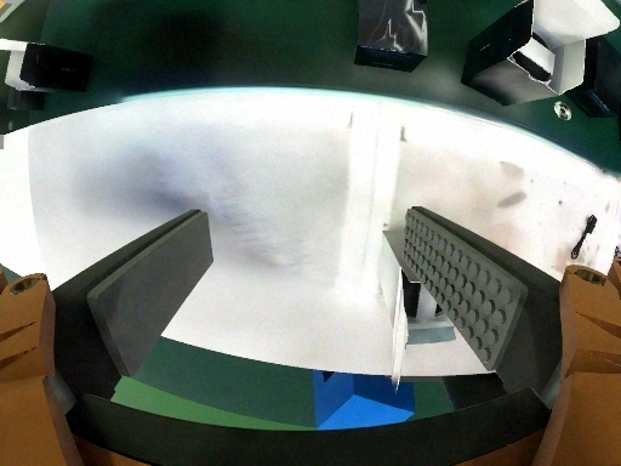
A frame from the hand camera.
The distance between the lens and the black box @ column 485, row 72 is 216 mm.
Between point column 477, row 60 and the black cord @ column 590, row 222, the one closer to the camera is point column 477, row 60.
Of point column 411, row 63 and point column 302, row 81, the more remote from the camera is point column 302, row 81.
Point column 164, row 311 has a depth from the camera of 60 mm.
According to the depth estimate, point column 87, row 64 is 299 mm from the camera.
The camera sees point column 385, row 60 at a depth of 255 mm.
